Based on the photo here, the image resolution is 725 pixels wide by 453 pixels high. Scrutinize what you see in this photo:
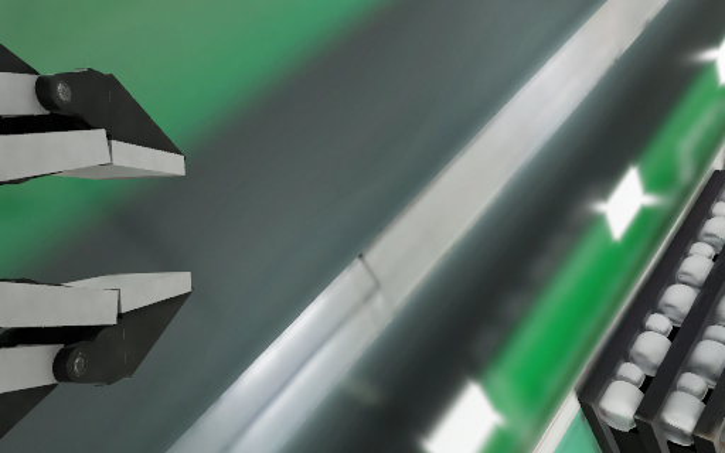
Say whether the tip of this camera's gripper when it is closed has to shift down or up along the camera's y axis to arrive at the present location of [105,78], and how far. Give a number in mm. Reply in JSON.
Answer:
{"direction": "up", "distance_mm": 35}

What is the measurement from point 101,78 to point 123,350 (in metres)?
0.07

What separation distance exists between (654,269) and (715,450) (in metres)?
0.30

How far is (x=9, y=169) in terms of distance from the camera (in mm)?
94

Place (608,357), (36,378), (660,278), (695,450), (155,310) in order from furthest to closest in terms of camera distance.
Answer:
1. (660,278)
2. (608,357)
3. (695,450)
4. (155,310)
5. (36,378)

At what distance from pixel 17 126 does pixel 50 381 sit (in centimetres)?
6.1

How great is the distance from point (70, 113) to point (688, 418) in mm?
764

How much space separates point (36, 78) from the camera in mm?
108

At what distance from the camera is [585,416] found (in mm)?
754

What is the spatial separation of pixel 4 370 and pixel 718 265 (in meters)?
0.93

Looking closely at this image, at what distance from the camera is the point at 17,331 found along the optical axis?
0.403ft

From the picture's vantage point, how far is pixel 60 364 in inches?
4.24

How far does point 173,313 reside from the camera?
5.93 inches

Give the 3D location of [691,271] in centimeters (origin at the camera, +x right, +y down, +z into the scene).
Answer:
(51.7, 7.0, 80.8)

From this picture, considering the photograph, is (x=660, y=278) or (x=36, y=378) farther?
(x=660, y=278)

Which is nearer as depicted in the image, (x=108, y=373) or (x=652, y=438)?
(x=108, y=373)

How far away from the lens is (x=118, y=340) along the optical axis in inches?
4.91

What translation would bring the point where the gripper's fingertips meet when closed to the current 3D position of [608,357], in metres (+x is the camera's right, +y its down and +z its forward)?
(0.430, 0.194, 0.597)

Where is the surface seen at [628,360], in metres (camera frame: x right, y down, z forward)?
(0.394, 0.199, 0.765)

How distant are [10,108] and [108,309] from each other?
0.05m

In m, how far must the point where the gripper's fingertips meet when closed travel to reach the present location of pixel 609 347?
0.77

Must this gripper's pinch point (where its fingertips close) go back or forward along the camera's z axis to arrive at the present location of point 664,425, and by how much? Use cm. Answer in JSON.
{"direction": "forward", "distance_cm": 49.8}

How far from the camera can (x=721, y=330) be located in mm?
716

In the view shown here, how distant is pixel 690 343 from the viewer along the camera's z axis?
0.71 meters

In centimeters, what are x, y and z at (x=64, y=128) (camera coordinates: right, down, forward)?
(-7.1, -2.4, 12.3)

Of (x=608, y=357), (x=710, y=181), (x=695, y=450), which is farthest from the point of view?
(x=710, y=181)

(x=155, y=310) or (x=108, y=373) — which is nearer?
(x=108, y=373)
